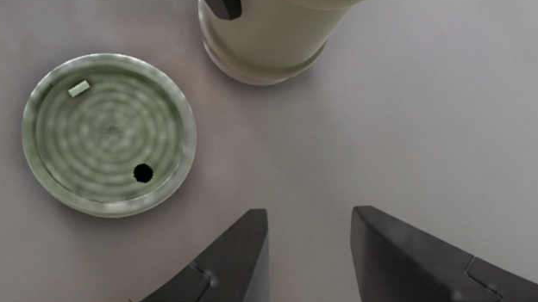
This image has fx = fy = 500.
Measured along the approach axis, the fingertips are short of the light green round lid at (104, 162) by 1.6 inches.
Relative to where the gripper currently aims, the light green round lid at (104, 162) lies 2.2 inches to the left and 0.1 inches up.
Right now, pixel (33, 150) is 3.3 inches from the gripper tips.
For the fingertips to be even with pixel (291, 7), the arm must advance 1.8 inches.
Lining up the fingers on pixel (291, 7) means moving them 0.1 inches to the left and 1.7 inches up.
